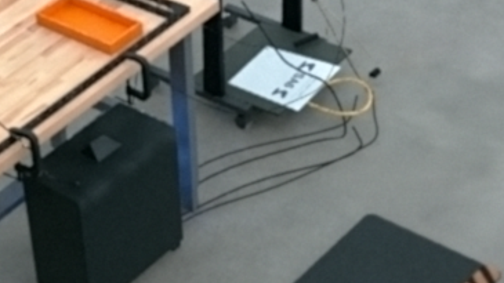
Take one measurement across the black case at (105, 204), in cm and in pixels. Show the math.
Physical size ≈ 61.0 cm
Edge pixels: (34, 265), (178, 143)
Apparent size = √((178 - 34)² + (265 - 143)²) = 189 px
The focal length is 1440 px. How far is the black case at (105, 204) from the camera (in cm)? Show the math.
Depth = focal length × physical size / apparent size = 1440 × 61.0 / 189 = 464.8 cm
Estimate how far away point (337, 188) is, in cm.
509.0
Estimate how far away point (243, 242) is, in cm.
489.6
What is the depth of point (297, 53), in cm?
560.5
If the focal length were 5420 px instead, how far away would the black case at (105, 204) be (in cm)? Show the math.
Depth = focal length × physical size / apparent size = 5420 × 61.0 / 189 = 1749.3 cm
